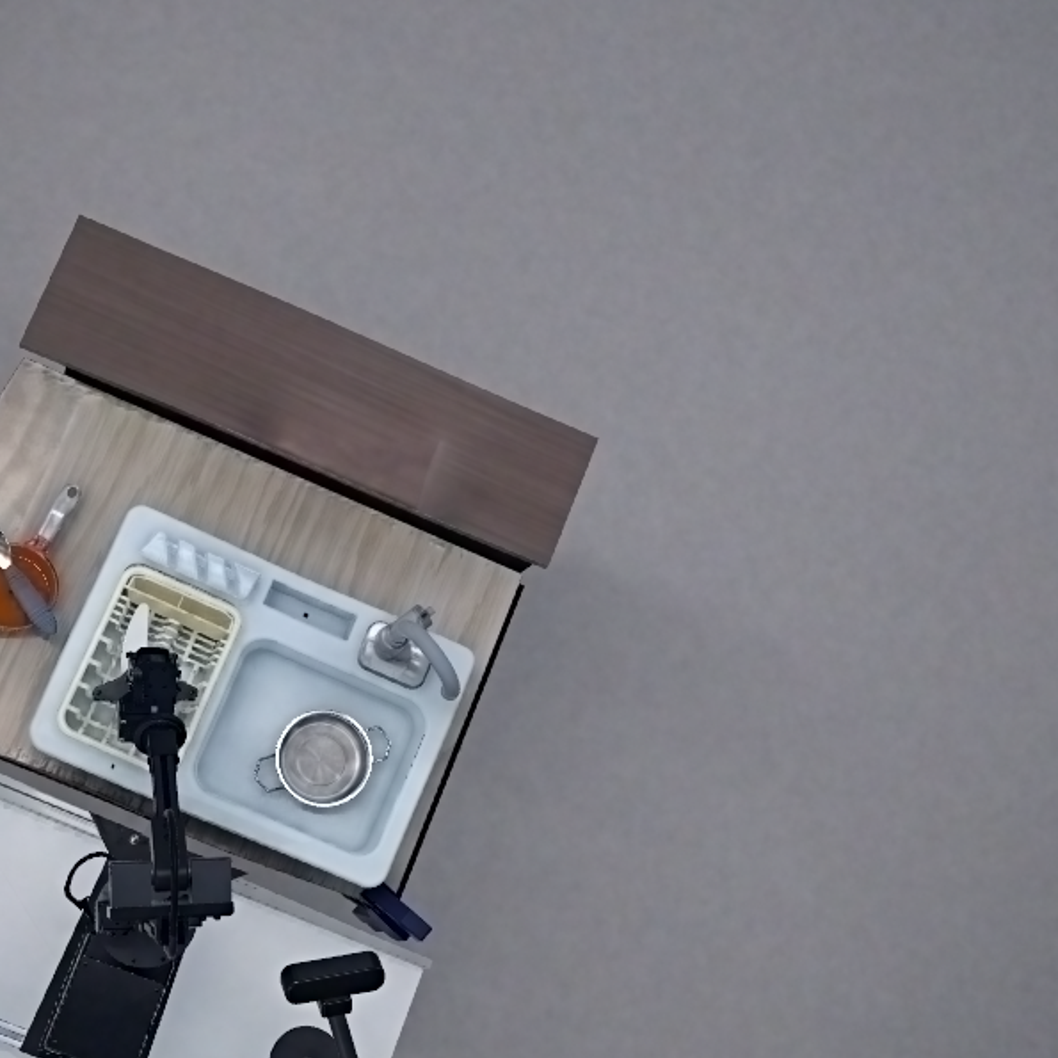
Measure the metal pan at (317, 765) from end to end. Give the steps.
True span ≈ 10.2 cm
Edges: (291, 796), (355, 720)
Span in pixels = √((355 - 291)² + (796 - 720)²) = 99 px
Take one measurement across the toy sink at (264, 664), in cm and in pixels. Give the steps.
True span ≈ 26.9 cm
Edges: (200, 819), (301, 576)
Span in pixels = √((301 - 200)² + (819 - 576)²) = 263 px
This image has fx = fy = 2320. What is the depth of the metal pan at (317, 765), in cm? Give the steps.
Distance from the camera = focal length × true span / span in pixels = 2320 × 10.2 / 99 = 239.0 cm
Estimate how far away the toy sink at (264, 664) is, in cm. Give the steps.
Distance from the camera = focal length × true span / span in pixels = 2320 × 26.9 / 263 = 237.3 cm
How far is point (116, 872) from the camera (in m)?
1.967
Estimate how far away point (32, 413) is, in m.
2.453
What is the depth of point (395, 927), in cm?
248.8
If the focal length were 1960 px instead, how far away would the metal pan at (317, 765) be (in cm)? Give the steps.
Distance from the camera = focal length × true span / span in pixels = 1960 × 10.2 / 99 = 201.9 cm
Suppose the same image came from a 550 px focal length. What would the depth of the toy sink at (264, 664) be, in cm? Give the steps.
Distance from the camera = focal length × true span / span in pixels = 550 × 26.9 / 263 = 56.3 cm
